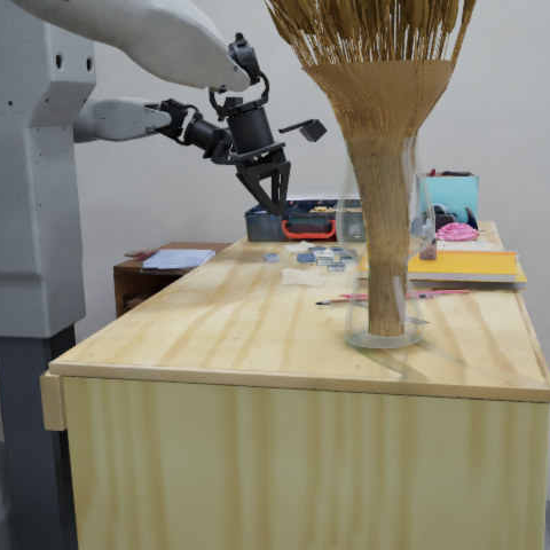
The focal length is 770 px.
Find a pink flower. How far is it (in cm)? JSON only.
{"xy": [463, 229], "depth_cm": 124.3}
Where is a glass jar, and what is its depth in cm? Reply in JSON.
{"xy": [386, 224], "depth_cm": 66.4}
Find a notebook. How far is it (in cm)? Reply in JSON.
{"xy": [418, 283], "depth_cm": 92.9}
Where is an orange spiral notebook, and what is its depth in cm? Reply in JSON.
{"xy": [452, 259], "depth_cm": 98.4}
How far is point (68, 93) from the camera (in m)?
1.394
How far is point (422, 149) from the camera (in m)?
2.021
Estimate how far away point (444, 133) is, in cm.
199.8
